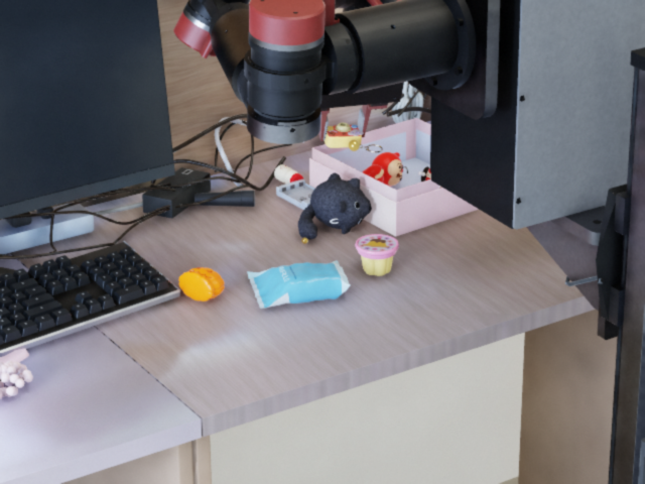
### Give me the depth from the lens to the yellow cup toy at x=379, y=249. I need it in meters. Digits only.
2.45

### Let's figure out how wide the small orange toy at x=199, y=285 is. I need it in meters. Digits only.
0.05

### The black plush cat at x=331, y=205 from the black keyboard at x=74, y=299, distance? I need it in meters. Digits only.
0.40

